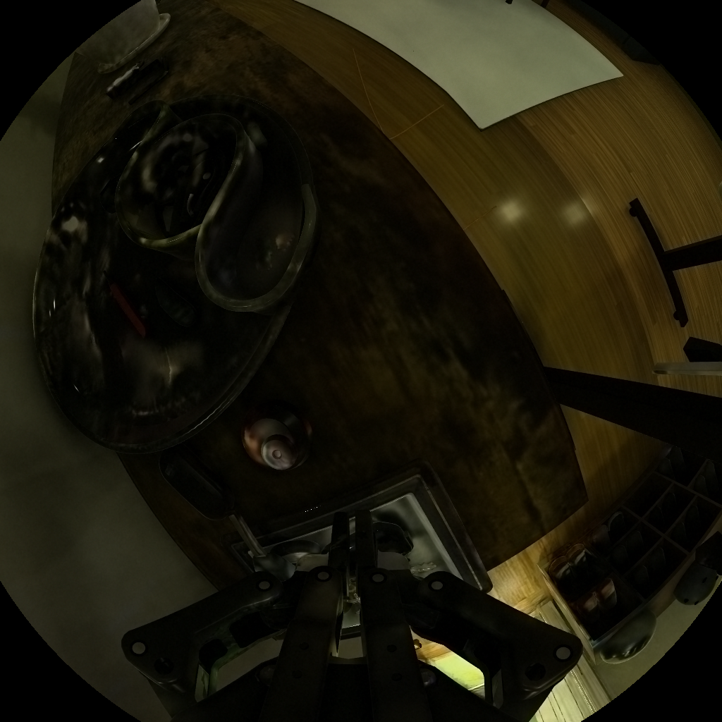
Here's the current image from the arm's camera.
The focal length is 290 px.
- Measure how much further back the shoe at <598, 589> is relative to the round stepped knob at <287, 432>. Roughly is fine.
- 18 in
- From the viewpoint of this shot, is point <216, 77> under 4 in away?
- no
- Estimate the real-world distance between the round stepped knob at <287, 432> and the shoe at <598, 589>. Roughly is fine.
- 54 in
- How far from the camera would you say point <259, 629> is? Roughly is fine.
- 3 in
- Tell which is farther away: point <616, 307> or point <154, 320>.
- point <616, 307>
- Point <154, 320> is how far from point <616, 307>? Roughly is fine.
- 56 in
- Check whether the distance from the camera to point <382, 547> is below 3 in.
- no
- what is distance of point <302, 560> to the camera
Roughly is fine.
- 4 in
